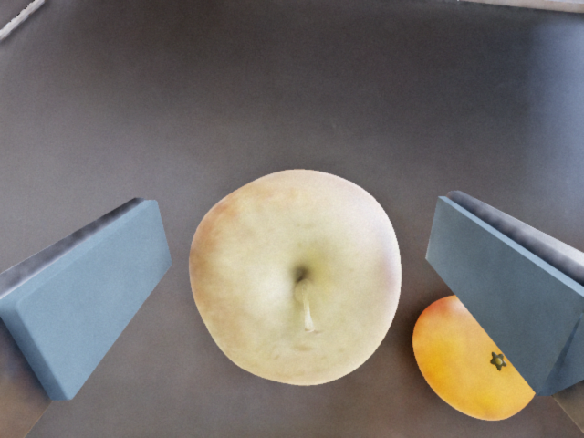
does the camera sit more than 10 centimetres from the apple at [323, 300]
True or false?
False

Depth to pixel [359, 255], please.
7.7 centimetres

Is pixel [432, 66] at a shallower depth than pixel [493, 431]? True or false?
False

Could you work out the distance between pixel [24, 69] and the apple at [323, 300]?
22.0 centimetres

Which is the closer of the two, pixel [390, 269] or pixel [522, 88]?
Pixel [390, 269]

Depth of pixel [432, 11] from the viewer?
16.3 centimetres

